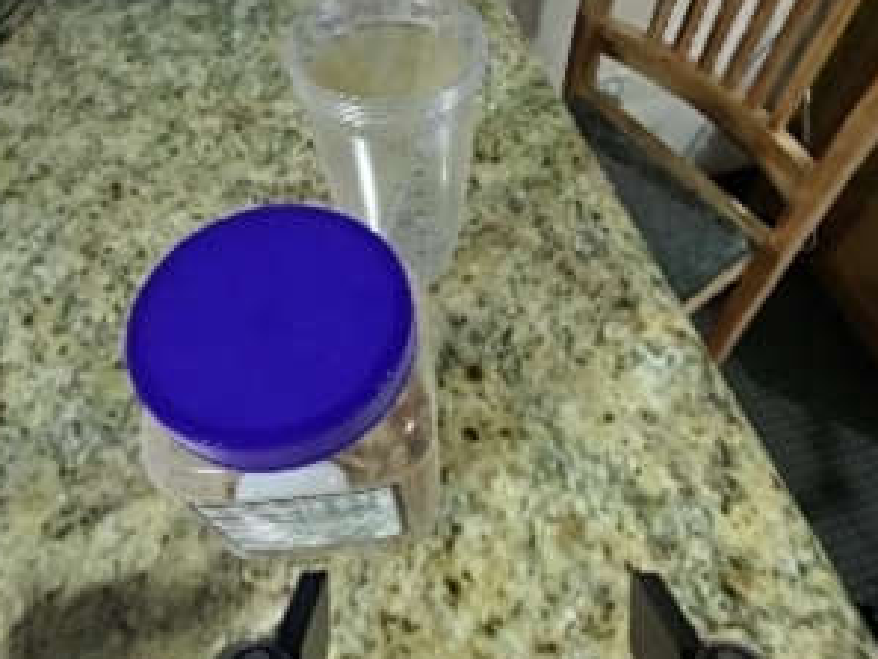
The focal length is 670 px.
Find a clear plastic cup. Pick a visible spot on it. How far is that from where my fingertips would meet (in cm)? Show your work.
Where the fingertips would meet: pixel (476, 586), depth ≈ 18.2 cm
Clear plastic cup: pixel (415, 54), depth ≈ 40.2 cm
Ahead = object depth - fingertip depth = 40.2 - 18.2 = 22.0 cm
Right of the fingertips ≈ -2.3 cm
Down from the fingertips ≈ -21.7 cm
Total distance = √(ahead² + right² + down²) = √(22.0² + (-2.3)² + (-21.7)²) = 31.0 cm
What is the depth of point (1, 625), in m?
0.361
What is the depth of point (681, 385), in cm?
43.1
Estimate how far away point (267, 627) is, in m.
0.357
